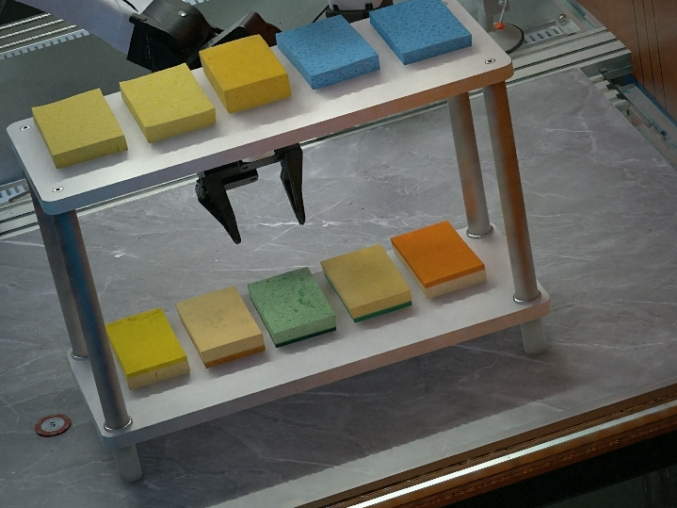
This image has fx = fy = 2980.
Q1. What's the z-distance of the yellow cleaning sponge at [233, 73] from the camera? (Unit: m) Round it.
A1. 3.1

Q2. What's the depth of the orange cleaning sponge at [448, 255] in this frame? (Unit: m) Round it.
A2. 3.2

Q3. how far pixel [297, 307] from the yellow cleaning sponge at [233, 73]
(Unit: m) Round it.
A3. 0.3

Q4. Any idea how far the blue cleaning sponge at [419, 28] is from the orange cleaning sponge at [448, 255]? (Unit: m) Round it.
A4. 0.3

Q5. distance pixel [39, 503] and pixel [93, 47]
(Unit: m) Round it.
A5. 1.1

